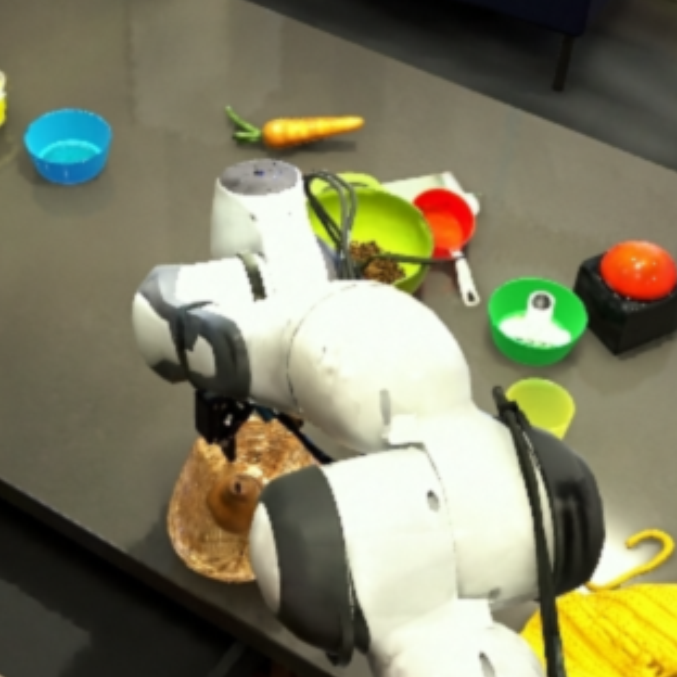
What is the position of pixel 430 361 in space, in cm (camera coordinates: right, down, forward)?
(5.6, 1.4, 86.2)

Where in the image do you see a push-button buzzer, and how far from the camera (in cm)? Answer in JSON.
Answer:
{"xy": [639, 307], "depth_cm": 170.5}

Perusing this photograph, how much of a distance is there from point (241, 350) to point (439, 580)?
26.0cm

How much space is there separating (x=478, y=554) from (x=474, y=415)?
0.099 meters

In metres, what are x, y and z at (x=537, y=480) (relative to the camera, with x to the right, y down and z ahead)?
(0.116, 0.084, 0.825)

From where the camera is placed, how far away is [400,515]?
808 mm

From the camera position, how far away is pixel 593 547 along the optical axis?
83.9cm

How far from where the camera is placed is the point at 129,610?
1.600 meters

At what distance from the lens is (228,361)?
3.278 feet

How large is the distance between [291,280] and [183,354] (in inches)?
5.37

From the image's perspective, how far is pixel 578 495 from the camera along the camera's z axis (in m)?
0.836

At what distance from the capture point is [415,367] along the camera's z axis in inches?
33.73

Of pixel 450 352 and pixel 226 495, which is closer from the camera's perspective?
pixel 450 352

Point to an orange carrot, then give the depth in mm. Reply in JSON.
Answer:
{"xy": [274, 131], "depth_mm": 1965}

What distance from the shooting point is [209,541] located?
4.956 feet

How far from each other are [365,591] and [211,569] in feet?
2.185

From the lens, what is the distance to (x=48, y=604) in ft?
5.244

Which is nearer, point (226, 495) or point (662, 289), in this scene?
point (226, 495)

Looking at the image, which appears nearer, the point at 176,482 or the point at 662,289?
the point at 176,482
